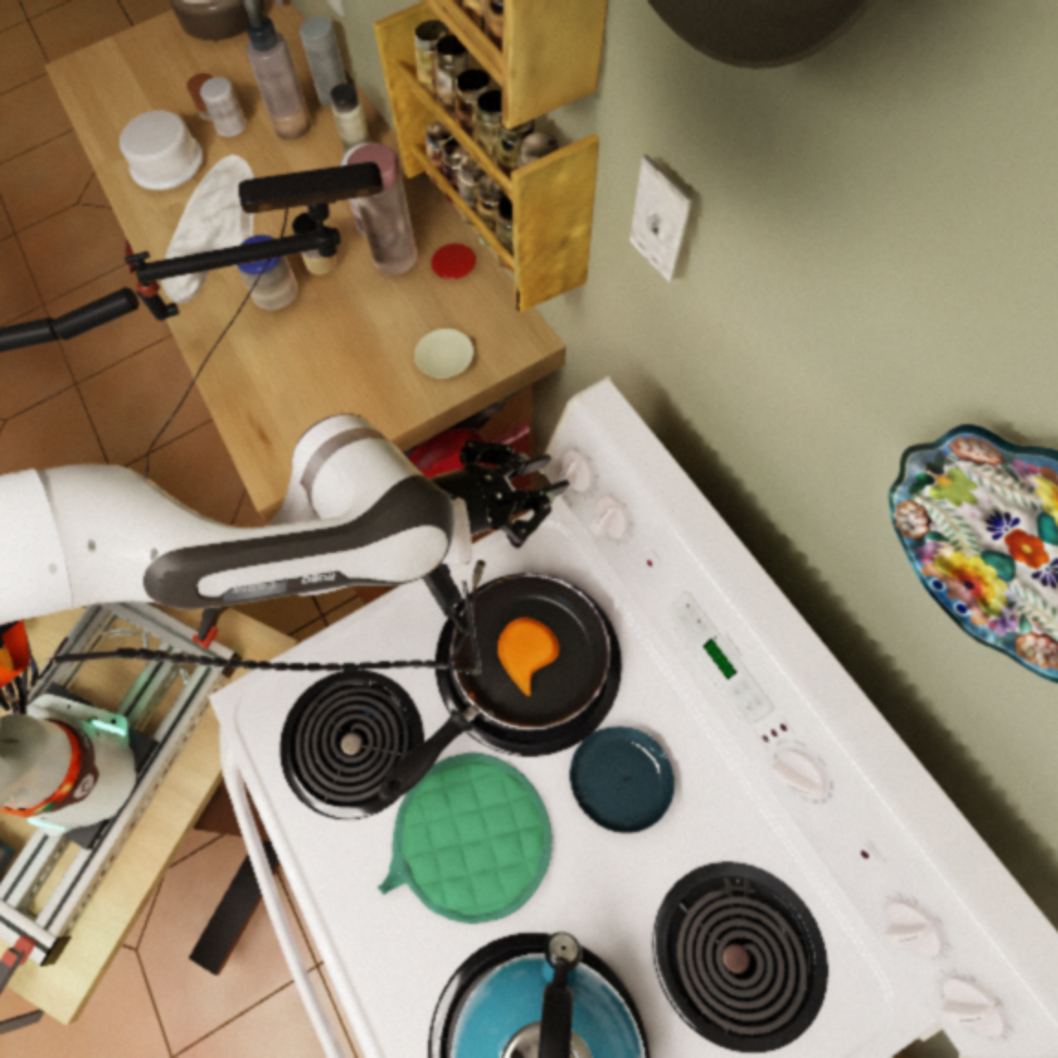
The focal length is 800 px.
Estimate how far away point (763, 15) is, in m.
0.470
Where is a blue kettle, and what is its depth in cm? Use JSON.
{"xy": [548, 992], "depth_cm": 77.2}
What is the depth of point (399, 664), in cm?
96.0
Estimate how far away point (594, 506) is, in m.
0.965
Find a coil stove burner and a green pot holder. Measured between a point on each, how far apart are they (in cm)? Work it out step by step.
Coil stove burner: pixel (741, 957), depth ≈ 89.8 cm
Green pot holder: pixel (498, 855), depth ≈ 96.6 cm
Offset across the image ≈ 28.4 cm
Depth offset = 96.6 − 89.8 = 6.8 cm
Straight-line distance = √(offset across the image² + depth offset²) = √(28.4² + 6.8²) = 29.2 cm
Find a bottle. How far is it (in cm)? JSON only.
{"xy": [263, 52], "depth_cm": 134.9}
